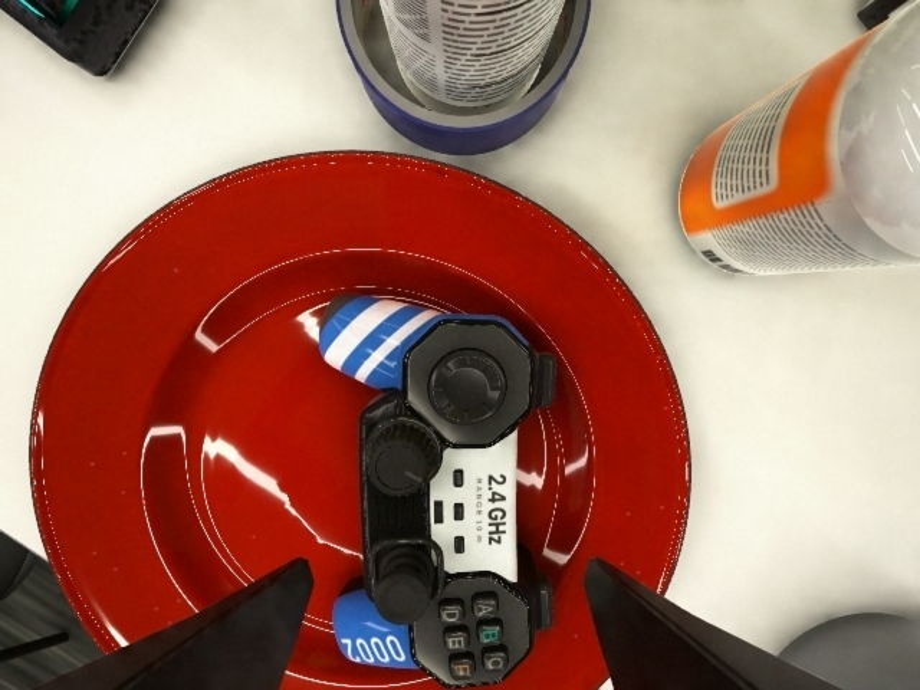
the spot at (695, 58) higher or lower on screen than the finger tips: Higher.
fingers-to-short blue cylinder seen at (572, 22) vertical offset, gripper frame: Up 134 millimetres.
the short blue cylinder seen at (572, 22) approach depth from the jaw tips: 109 millimetres.
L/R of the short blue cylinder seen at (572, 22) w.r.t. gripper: Right.
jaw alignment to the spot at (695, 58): Right 97 millimetres; up 126 millimetres.
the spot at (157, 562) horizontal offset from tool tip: Left 127 millimetres.
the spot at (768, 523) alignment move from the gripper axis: Right 146 millimetres; down 58 millimetres.
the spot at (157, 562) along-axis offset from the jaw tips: 40 millimetres.
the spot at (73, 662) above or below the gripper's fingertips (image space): Below.
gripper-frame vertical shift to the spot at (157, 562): Down 61 millimetres.
